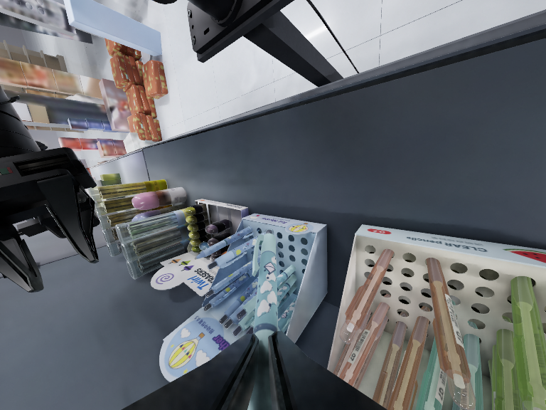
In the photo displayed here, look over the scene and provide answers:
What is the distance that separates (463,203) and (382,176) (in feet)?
0.244

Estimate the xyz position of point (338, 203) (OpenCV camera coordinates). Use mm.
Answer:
(92, -2, 248)

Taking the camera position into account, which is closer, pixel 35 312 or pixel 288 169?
pixel 288 169

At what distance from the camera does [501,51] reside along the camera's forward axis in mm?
140

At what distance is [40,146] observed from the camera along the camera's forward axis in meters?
0.200

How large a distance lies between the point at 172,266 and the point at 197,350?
0.224m

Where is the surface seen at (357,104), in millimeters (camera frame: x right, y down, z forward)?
(99, -117, 208)

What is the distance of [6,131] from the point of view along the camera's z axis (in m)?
0.154

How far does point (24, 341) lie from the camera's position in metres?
0.271

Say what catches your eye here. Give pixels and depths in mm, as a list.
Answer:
- cylindrical container (170, 196): 485 mm
- brown pencil (444, 324): 119 mm
- reddish-brown pencil (362, 295): 148 mm

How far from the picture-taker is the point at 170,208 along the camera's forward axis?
1.643 ft

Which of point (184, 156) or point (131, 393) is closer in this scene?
point (131, 393)

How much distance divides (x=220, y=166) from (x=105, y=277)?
15.13 inches

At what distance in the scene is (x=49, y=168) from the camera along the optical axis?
6.21 inches

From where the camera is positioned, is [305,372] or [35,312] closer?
[305,372]

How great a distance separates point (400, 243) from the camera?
7.17 inches

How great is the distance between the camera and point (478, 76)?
0.149m

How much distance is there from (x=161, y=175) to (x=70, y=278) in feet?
1.145
